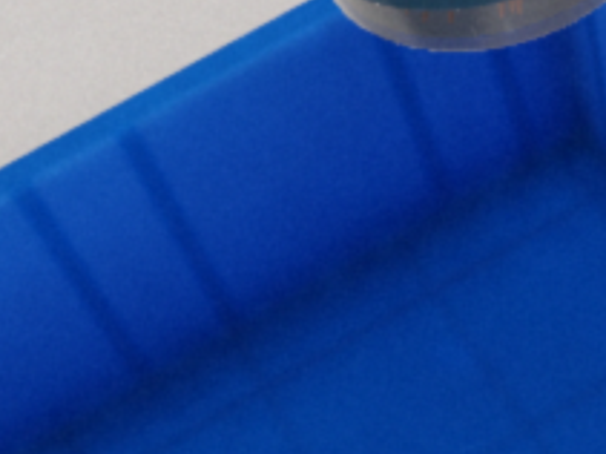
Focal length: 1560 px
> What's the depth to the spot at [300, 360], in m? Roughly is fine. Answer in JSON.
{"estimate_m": 0.36}
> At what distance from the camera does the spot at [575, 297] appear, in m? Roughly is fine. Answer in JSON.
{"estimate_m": 0.34}
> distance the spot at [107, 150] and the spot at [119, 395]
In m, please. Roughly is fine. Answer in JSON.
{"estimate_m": 0.07}
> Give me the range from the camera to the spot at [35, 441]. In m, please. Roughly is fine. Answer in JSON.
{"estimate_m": 0.36}
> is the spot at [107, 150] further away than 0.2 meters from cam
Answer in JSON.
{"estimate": true}
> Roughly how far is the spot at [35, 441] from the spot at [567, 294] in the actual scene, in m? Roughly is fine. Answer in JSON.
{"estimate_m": 0.13}
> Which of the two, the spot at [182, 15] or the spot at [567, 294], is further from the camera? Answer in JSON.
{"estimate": "spot at [182, 15]"}
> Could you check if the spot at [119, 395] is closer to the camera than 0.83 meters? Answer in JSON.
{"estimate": true}
